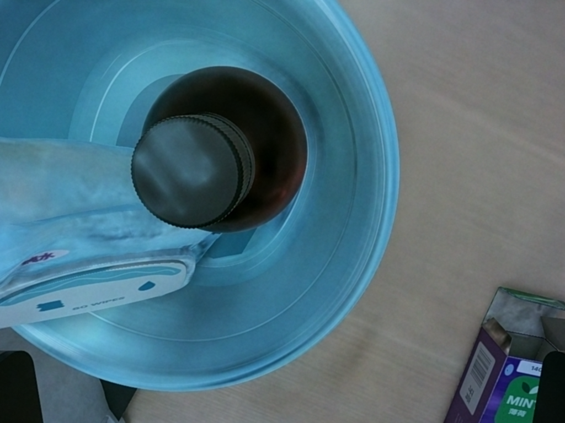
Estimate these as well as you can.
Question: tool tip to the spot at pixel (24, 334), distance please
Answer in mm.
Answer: 225 millimetres

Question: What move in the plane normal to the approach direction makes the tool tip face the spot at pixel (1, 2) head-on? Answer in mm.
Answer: Left by 140 millimetres, up by 106 millimetres

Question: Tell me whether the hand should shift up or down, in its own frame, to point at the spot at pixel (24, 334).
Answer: Down

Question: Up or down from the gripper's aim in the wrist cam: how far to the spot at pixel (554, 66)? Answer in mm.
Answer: Up by 88 millimetres

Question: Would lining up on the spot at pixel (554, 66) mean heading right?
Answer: Yes

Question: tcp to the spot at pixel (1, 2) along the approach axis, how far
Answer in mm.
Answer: 141 millimetres

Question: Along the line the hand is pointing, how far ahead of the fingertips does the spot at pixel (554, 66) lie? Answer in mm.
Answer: 217 millimetres

